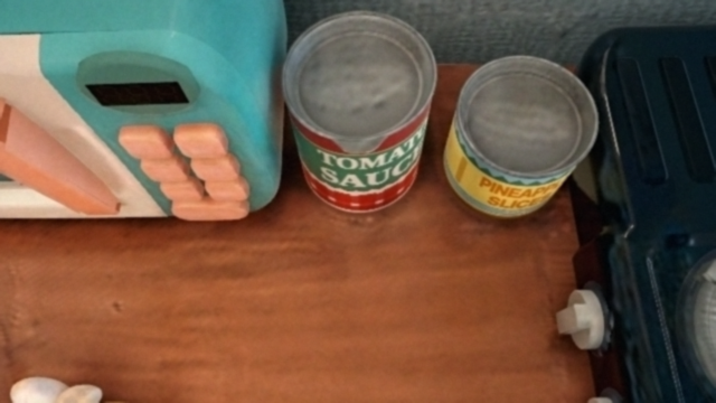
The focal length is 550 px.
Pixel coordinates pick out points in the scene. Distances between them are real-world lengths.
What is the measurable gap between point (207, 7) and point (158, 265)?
0.154m

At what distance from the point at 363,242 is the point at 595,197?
11.8cm

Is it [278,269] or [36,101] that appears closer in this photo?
[36,101]

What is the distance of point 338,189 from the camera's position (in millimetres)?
274

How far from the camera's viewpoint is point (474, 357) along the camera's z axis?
270mm

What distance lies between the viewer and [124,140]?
0.205 m

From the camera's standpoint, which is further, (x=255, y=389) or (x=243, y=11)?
(x=255, y=389)

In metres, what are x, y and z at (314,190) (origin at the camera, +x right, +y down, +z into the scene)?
(-0.023, -0.006, 0.299)

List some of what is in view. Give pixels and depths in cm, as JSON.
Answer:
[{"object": "stove knob", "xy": [589, 308], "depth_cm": 24.9}]

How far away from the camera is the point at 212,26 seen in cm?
18.5

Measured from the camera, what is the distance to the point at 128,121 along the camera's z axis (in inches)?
7.96

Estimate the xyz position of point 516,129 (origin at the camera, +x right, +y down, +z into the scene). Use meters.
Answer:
(0.076, -0.034, 0.264)

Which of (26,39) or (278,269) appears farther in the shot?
(278,269)

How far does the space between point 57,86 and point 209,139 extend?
0.051 meters

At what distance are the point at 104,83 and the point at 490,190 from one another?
0.176 metres

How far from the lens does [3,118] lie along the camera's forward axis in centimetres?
19.0

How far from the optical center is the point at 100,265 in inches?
11.44

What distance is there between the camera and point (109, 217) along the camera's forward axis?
30.1cm
